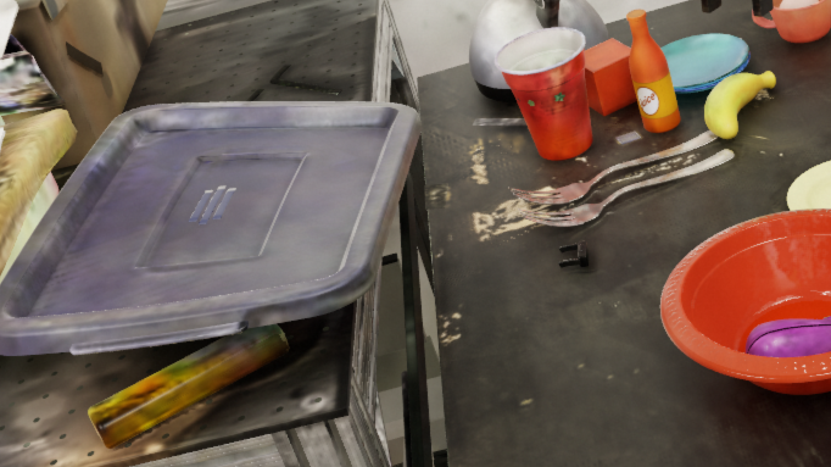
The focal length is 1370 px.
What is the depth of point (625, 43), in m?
1.357
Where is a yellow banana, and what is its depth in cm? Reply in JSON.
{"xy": [723, 120], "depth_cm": 113.5}
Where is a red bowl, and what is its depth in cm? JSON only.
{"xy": [830, 248], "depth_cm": 92.6}
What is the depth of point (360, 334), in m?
0.949
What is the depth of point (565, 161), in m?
1.189
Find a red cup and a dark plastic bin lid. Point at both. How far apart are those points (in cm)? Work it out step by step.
Red cup: pixel (558, 129), depth ≈ 117.0 cm
Dark plastic bin lid: pixel (205, 267), depth ≈ 92.4 cm
Gap in the image plane ≈ 27.3 cm
Depth gap = 117.0 - 92.4 = 24.6 cm
Total distance = √(gap in the image plane² + depth gap²) = √(27.3² + 24.6²) = 36.7 cm
